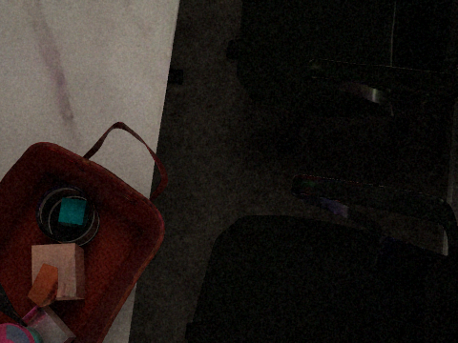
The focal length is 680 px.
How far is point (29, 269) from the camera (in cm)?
112.1
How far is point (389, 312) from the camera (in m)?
1.366
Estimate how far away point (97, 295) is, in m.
1.106
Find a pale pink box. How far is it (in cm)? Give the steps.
Position in the image: (58, 279)
Edge pixels: (54, 243), (56, 299)
Size in the image = sqrt((56 - 54)**2 + (299 - 243)**2) = 56 px
Real size ~ 8.3 cm
Distance = focal length * real size / size in the image = 680 * 8.3 / 56 = 100.8 cm
